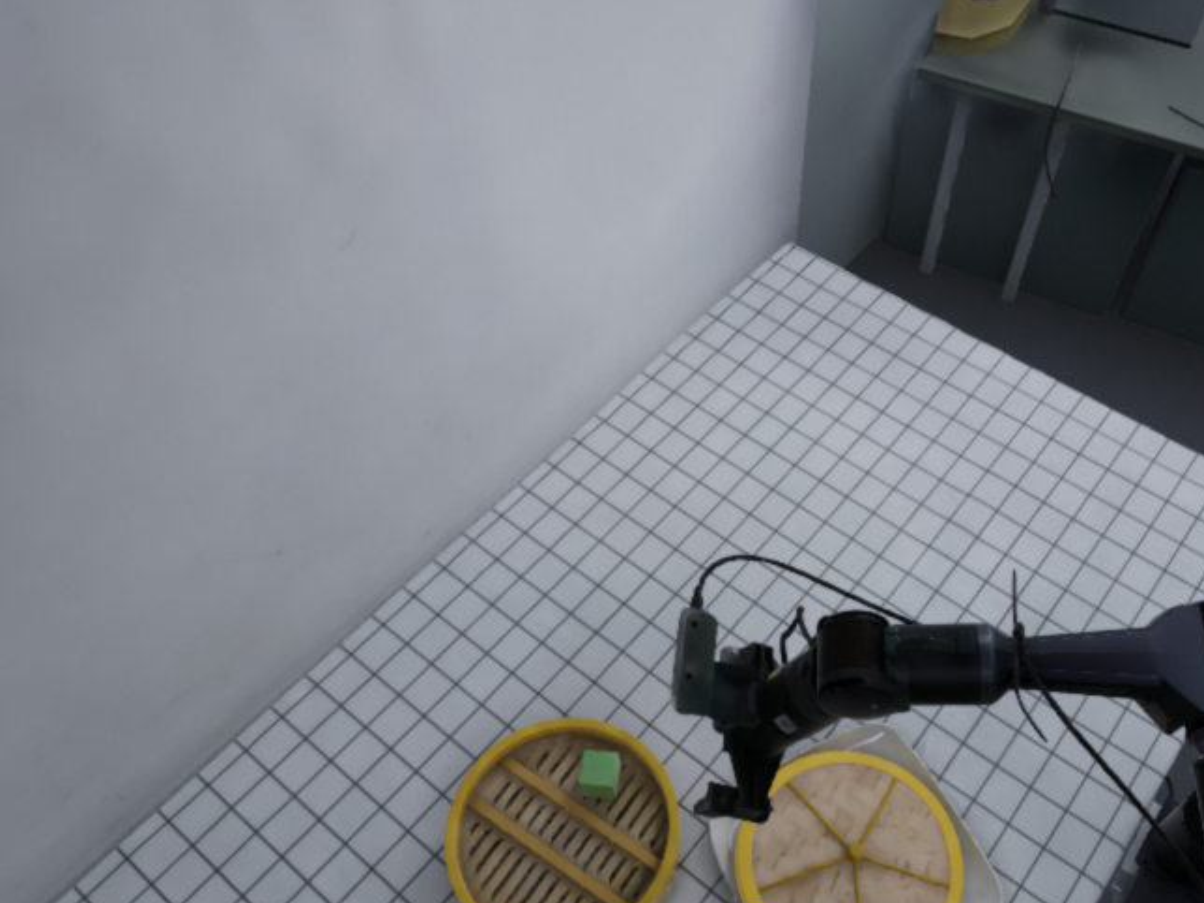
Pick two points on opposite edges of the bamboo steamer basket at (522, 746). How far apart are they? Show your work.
Physical size ≈ 22.1 cm
Edges: (444, 842), (680, 842)
Size in pixels = 680 - 444 = 236 px
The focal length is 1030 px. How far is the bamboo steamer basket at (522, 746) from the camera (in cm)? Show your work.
Distance from the camera = focal length × physical size / size in pixels = 1030 × 22.1 / 236 = 96.5 cm
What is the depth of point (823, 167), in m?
2.201
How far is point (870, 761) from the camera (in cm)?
104.8
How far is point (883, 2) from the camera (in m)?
2.028
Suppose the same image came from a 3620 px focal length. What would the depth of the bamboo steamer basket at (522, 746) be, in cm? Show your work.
Distance from the camera = focal length × physical size / size in pixels = 3620 × 22.1 / 236 = 339.0 cm
